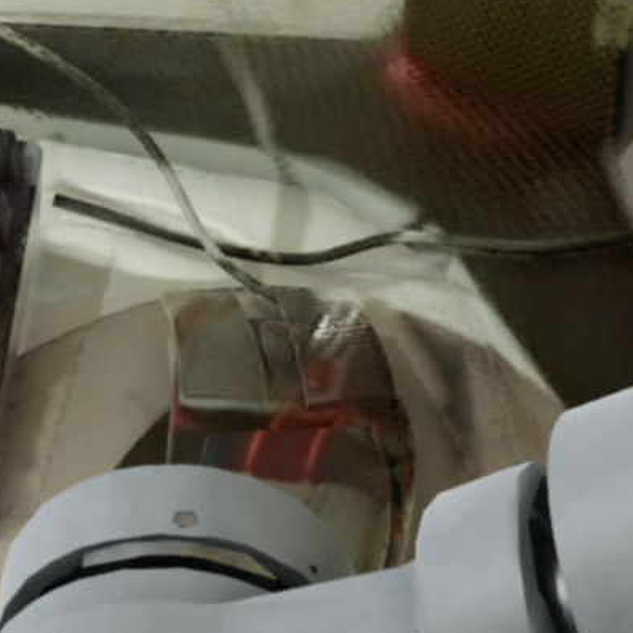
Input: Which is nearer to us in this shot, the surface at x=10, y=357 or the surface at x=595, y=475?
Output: The surface at x=595, y=475.
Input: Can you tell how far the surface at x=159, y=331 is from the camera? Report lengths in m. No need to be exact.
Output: 1.15m.
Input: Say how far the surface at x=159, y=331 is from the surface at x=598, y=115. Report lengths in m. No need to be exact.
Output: 0.15m.
